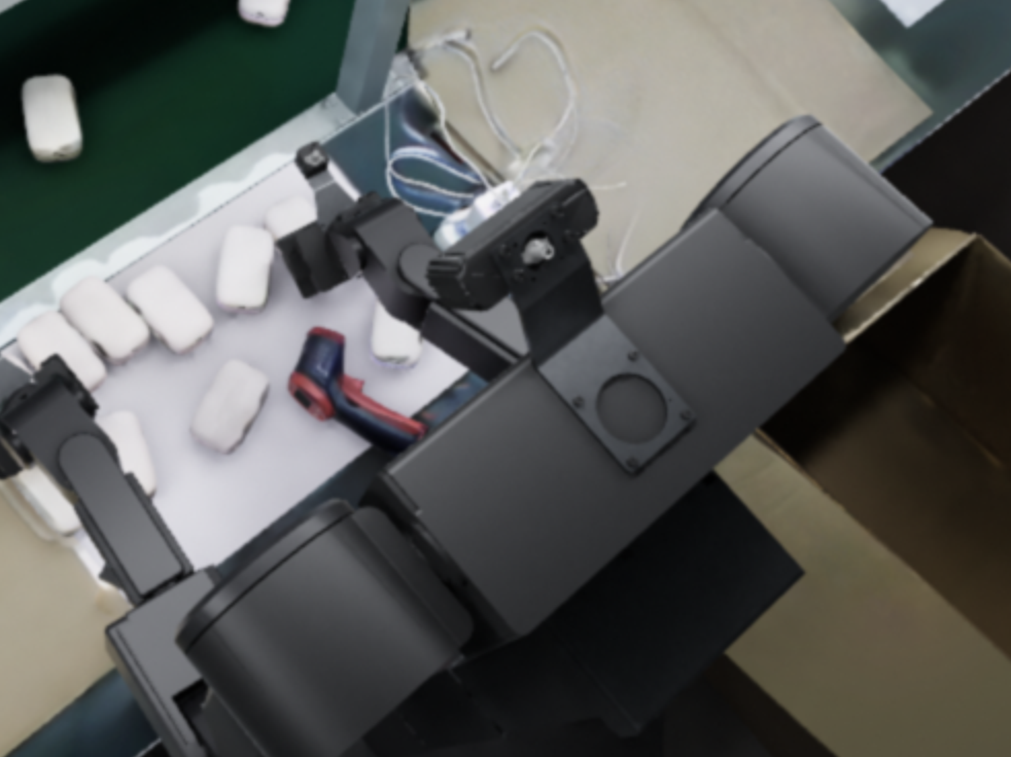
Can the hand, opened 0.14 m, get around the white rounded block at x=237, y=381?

yes

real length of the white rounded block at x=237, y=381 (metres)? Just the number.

0.09

